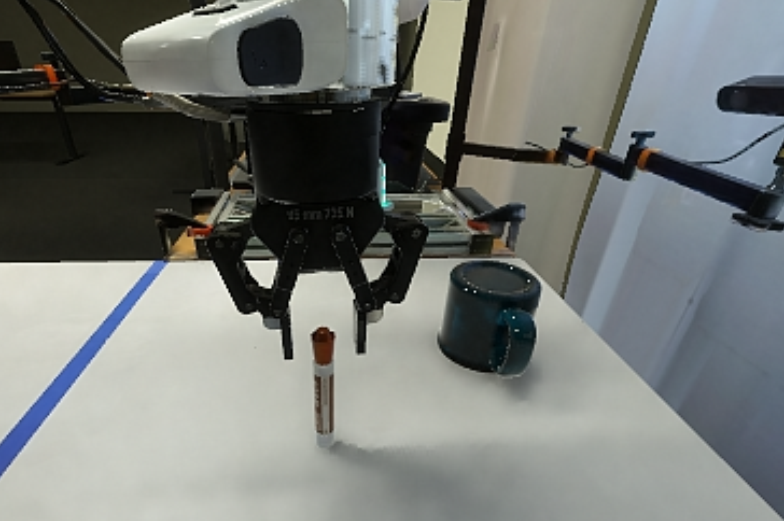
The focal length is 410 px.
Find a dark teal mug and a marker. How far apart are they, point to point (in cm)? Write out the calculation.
Dark teal mug: at (487, 313), depth ~ 41.3 cm
Marker: at (322, 399), depth ~ 32.9 cm
Difference in the image plane ~ 17.7 cm
Depth difference = 41.3 - 32.9 = 8.4 cm
Total distance = sqrt(difference in the image plane**2 + depth difference**2) = sqrt(17.7**2 + 8.4**2) = 19.6 cm
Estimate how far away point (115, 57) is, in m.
0.222
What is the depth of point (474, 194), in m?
0.864
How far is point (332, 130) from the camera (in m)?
0.199
